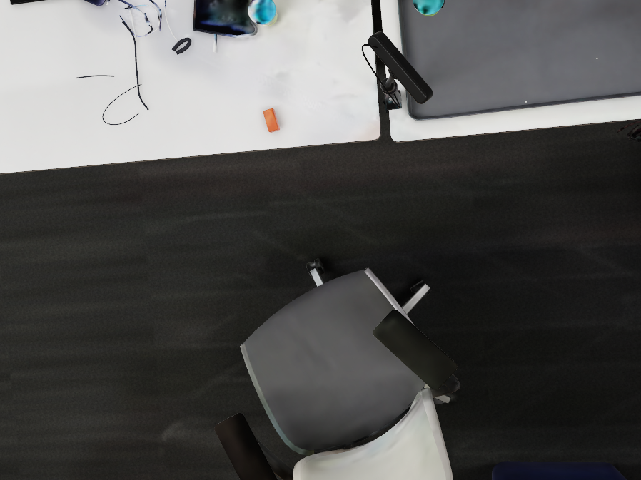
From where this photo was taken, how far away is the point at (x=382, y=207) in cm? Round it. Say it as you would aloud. Two hundred seventy-six centimetres
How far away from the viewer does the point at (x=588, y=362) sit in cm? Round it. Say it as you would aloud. Two hundred sixty-nine centimetres
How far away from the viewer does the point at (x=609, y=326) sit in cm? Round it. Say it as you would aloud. Two hundred sixty-seven centimetres
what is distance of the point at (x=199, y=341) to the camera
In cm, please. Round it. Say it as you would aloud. Two hundred eighty-eight centimetres
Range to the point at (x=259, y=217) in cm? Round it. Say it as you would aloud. Two hundred eighty-two centimetres
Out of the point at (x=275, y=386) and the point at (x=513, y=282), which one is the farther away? The point at (x=513, y=282)
